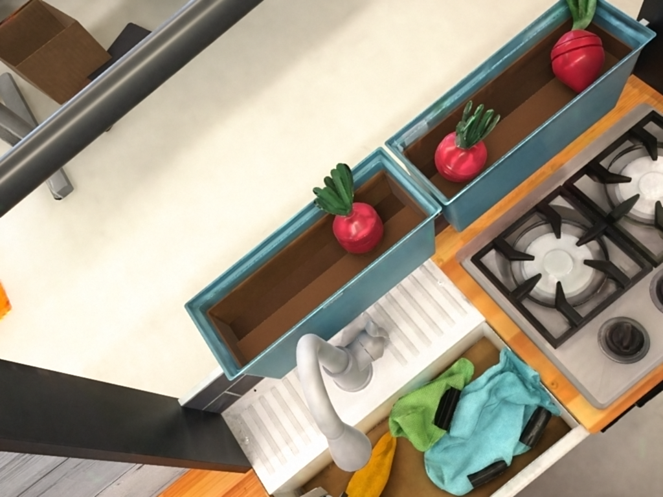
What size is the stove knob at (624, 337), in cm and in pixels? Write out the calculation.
Real size ~ 3.7 cm
Endpoints: (624, 321), (624, 356)
Apparent size = 356 - 321 = 35 px
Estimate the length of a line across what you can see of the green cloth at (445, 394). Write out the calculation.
Real size ~ 11.7 cm
Endpoints: (399, 436), (473, 369)
Apparent size = sqrt((473 - 399)**2 + (436 - 369)**2) = 100 px
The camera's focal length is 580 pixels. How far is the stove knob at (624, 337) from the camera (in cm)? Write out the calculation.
Distance from the camera = focal length * real size / apparent size = 580 * 3.7 / 35 = 61.3 cm
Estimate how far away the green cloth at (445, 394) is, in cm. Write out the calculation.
Distance from the camera = focal length * real size / apparent size = 580 * 11.7 / 100 = 67.9 cm
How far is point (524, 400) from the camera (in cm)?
66.8
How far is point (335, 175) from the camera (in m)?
0.538
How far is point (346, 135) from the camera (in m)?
1.491
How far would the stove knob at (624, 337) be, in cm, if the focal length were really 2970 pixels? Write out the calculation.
Distance from the camera = focal length * real size / apparent size = 2970 * 3.7 / 35 = 314.0 cm
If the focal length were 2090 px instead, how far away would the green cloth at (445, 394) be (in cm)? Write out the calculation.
Distance from the camera = focal length * real size / apparent size = 2090 * 11.7 / 100 = 244.5 cm
